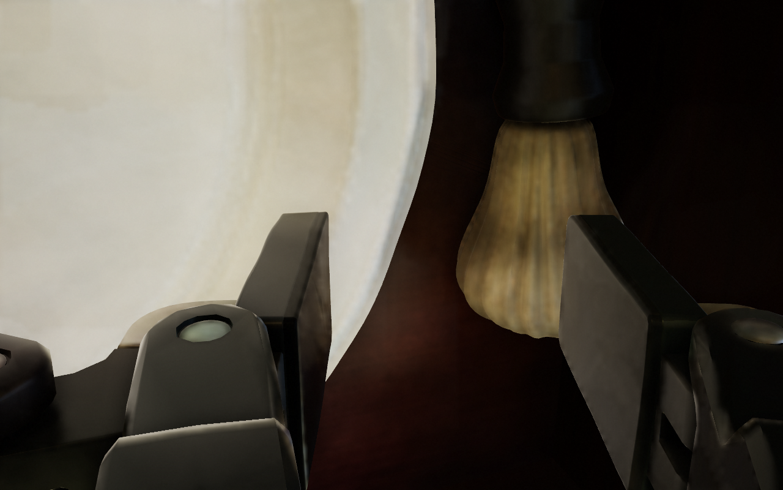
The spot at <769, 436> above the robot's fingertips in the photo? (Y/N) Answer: N
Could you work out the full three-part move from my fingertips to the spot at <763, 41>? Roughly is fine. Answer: Right by 8cm, up by 3cm, forward by 8cm
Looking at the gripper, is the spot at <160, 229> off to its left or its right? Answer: Left
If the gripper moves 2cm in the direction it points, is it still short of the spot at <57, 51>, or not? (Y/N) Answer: Y
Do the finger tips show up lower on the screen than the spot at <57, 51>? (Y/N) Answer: Y
